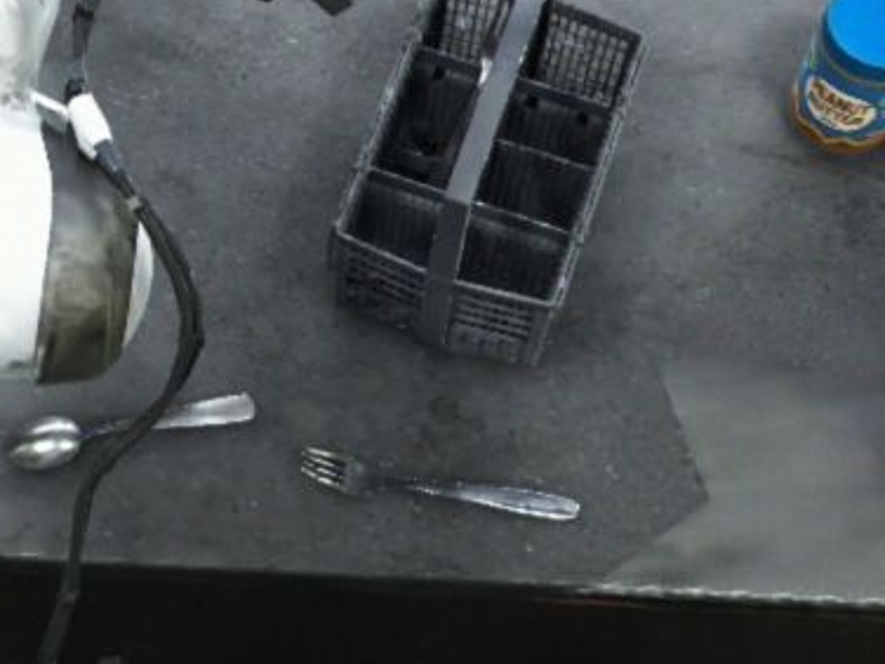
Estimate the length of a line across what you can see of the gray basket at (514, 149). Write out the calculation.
Physical span ≈ 15.3 cm
Edge pixels: (381, 102), (604, 178)
Apparent span = √((604 - 381)² + (178 - 102)²) = 236 px
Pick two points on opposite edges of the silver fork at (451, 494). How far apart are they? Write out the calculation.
Physical span ≈ 17.1 cm
Edge pixels: (313, 467), (571, 518)
Apparent span = √((571 - 313)² + (518 - 467)²) = 263 px
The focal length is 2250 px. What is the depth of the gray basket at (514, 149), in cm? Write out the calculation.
Distance from the camera = focal length · physical span / apparent span = 2250 · 15.3 / 236 = 145.9 cm
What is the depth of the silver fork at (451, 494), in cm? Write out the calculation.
Distance from the camera = focal length · physical span / apparent span = 2250 · 17.1 / 263 = 146.3 cm
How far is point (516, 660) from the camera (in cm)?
238.8
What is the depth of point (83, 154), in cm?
98.7
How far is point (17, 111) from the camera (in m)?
0.99
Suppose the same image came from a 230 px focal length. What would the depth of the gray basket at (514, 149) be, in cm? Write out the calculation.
Distance from the camera = focal length · physical span / apparent span = 230 · 15.3 / 236 = 14.9 cm
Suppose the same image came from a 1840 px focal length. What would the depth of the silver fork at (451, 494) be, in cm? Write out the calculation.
Distance from the camera = focal length · physical span / apparent span = 1840 · 17.1 / 263 = 119.6 cm
